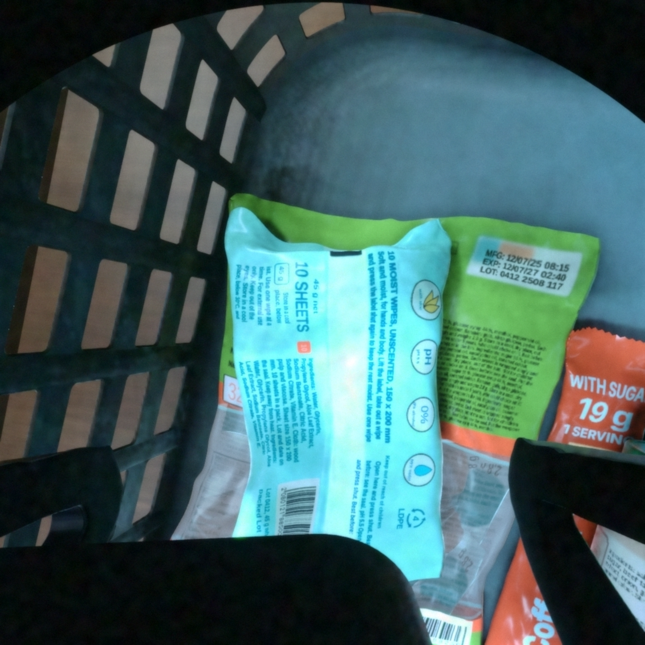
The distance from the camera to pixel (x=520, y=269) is 17.2 centimetres.
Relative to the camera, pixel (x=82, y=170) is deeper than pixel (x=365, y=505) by 9.0 centimetres.
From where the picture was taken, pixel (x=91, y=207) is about 11.6 centimetres away.
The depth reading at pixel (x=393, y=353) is 14.9 centimetres.
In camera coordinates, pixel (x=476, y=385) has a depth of 17.2 centimetres.
